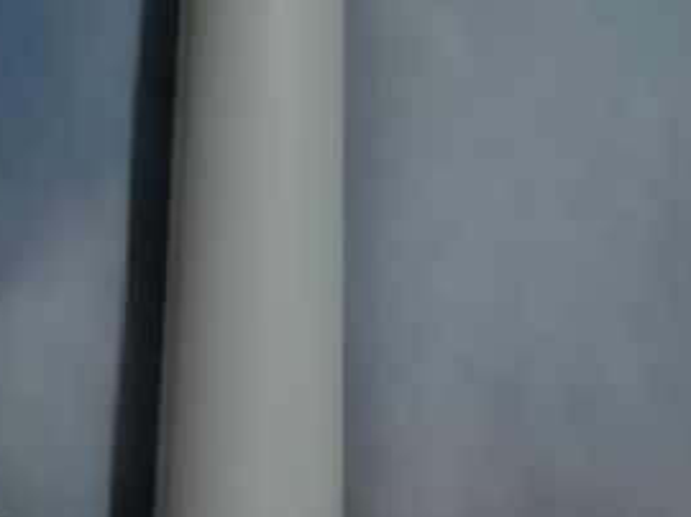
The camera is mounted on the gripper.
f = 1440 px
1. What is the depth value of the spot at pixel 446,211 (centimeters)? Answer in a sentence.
The distance from the camera to the spot at pixel 446,211 comes out to 14.5 cm.
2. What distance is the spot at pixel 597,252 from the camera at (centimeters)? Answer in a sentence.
The spot at pixel 597,252 lies at roughly 14.5 cm from the camera.
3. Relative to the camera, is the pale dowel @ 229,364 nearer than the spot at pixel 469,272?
yep
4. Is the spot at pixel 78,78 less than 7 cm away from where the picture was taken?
nope
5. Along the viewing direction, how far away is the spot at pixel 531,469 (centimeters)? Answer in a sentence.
In this image, the depth of the spot at pixel 531,469 is roughly 13.5 cm.
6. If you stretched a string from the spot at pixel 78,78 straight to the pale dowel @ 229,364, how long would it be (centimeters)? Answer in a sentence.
The pale dowel @ 229,364 lies at a distance from the spot at pixel 78,78 of about 4.3 cm.
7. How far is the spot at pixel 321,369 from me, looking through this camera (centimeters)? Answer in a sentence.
The estimated depth of the spot at pixel 321,369 from the camera is 12.2 cm.
